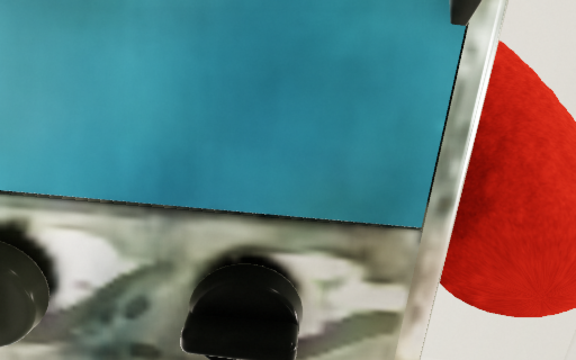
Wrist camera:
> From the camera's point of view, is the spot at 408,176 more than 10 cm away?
Yep.
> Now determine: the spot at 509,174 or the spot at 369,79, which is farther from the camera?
The spot at 509,174.
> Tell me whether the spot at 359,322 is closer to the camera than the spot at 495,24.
Nope.
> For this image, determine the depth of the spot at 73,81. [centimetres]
Roughly 16.1 cm.
